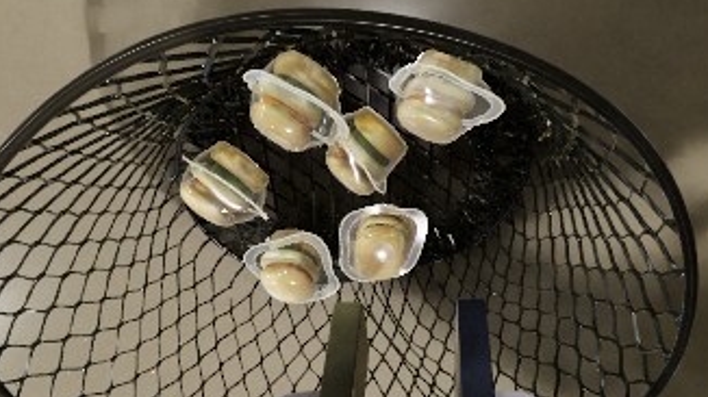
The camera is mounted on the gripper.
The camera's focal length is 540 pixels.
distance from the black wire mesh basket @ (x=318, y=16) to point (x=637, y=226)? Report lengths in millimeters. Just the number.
204

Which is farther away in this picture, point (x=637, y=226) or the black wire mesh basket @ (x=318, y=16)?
point (x=637, y=226)

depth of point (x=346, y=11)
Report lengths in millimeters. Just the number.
96

